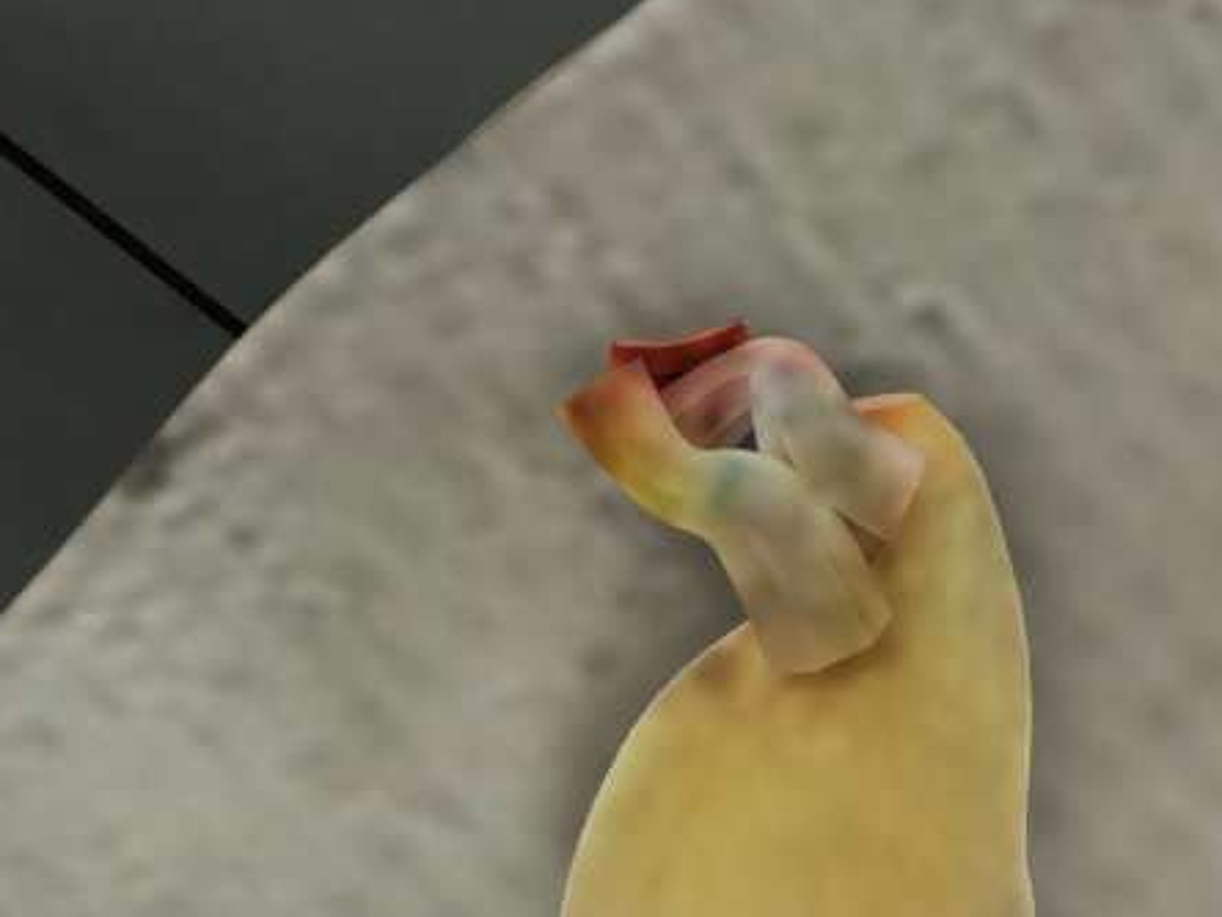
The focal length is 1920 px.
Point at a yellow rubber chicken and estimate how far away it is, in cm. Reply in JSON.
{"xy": [854, 758], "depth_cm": 16.1}
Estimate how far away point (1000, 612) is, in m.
0.169
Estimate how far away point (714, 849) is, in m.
0.162
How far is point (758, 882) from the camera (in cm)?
16.0
